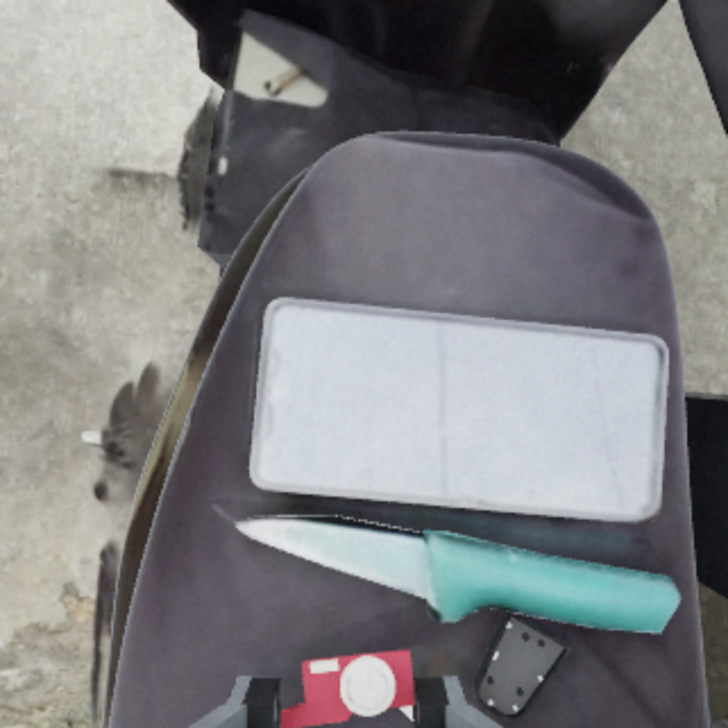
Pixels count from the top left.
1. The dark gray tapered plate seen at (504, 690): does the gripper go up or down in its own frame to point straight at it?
down
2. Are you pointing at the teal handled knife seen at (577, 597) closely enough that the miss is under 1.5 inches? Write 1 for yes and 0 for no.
0
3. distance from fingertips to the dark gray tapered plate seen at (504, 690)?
about 3.0 inches
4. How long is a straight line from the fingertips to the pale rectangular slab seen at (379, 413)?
about 3.8 inches
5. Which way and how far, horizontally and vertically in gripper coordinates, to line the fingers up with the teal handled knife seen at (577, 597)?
3.5 inches right, 0.8 inches up
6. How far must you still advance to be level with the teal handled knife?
about 1.2 inches
